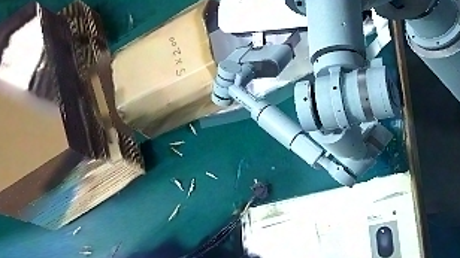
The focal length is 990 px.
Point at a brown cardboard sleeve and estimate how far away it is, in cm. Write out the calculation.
Pixel: (157, 103)
Edges: (155, 26), (195, 119)
Apparent span = sqrt((195 - 155)^2 + (119 - 26)^2) = 101 px
Physical span: about 26.0 cm
Depth = focal length * physical span / apparent span = 990 * 26.0 / 101 = 254.9 cm
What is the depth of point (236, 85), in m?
2.139
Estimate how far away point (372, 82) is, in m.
1.570
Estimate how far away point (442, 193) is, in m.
2.579
